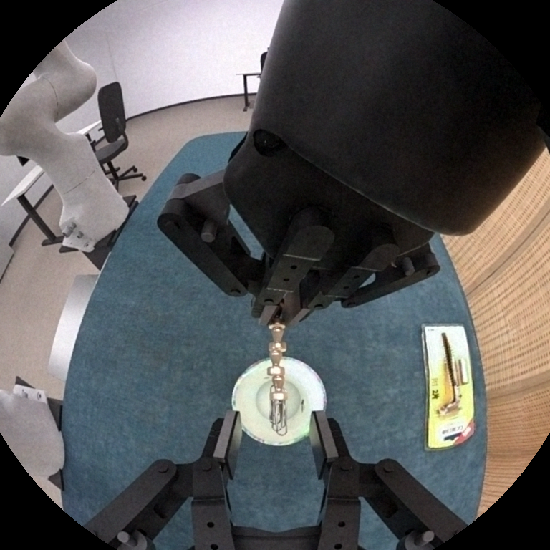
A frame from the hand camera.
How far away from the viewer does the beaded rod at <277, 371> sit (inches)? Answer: Looks like 4.9 inches.
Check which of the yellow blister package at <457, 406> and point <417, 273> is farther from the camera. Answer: The yellow blister package at <457, 406> is the farther one.
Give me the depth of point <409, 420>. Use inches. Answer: That's 8.0 inches.
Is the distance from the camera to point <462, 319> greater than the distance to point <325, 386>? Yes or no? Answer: Yes
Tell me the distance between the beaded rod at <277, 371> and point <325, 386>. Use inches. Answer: I get 5.9 inches.
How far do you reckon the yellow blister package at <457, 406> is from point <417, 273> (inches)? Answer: Straight line: 11.2 inches.
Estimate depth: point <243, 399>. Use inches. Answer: The camera is 7.1 inches from point <243, 399>.
